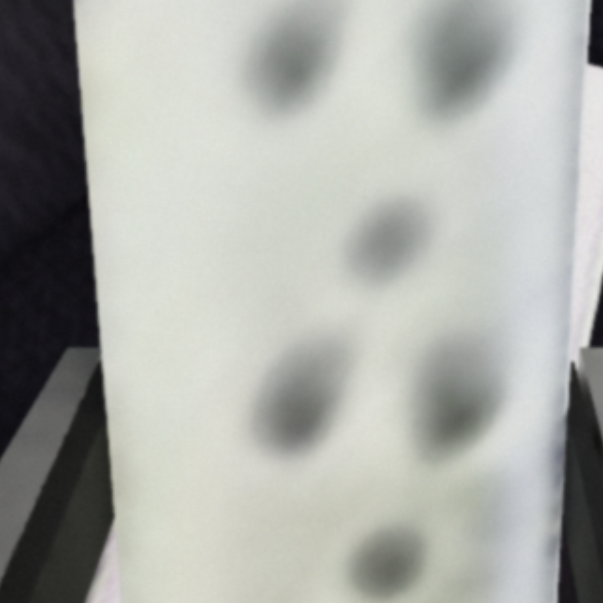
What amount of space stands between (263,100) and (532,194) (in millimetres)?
28

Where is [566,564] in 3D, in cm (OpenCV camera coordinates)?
(4.7, 4.6, 17.8)

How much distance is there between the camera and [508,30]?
0.305 feet

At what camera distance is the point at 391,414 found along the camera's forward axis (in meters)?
0.106

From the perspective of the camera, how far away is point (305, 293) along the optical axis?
0.103m

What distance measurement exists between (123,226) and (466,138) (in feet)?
0.116

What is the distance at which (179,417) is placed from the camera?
0.109m

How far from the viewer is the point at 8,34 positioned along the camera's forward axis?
187 mm

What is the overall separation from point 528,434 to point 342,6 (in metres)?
0.048

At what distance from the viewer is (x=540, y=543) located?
109mm

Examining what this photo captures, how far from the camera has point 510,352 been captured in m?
0.103

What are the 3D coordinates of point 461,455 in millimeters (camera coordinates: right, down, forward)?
(17, 16, 107)

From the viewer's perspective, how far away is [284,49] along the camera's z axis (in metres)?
0.096

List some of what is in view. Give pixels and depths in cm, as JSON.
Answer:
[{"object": "white rectangular block", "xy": [273, 340], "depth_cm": 10.5}]

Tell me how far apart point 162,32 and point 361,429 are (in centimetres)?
4.5
